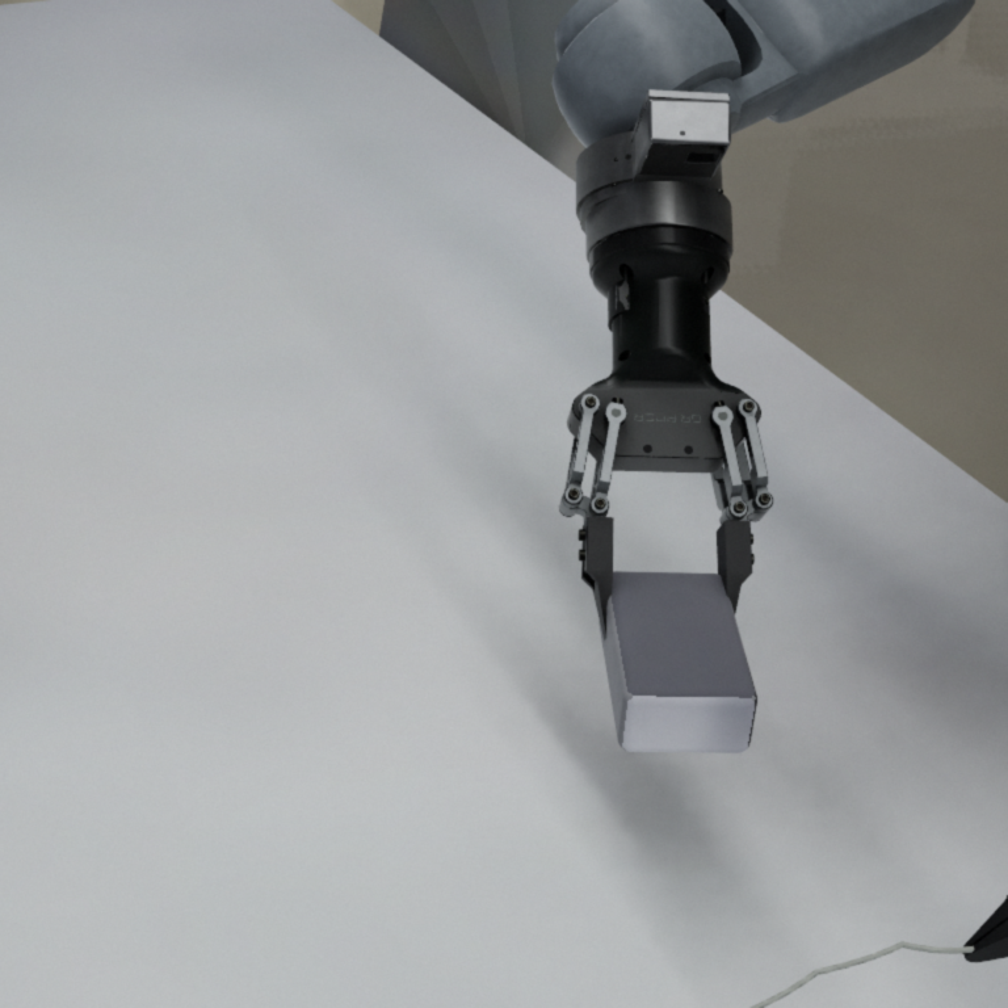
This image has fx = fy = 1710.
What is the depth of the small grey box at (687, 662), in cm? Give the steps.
Physical size ≈ 6.8 cm
Endpoints: (605, 662), (747, 662)
Apparent size = 747 - 605 = 142 px
Depth = focal length · physical size / apparent size = 1710 · 6.8 / 142 = 81.9 cm
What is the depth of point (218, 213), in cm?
145.4
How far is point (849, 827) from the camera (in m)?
0.839
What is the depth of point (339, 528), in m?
1.043
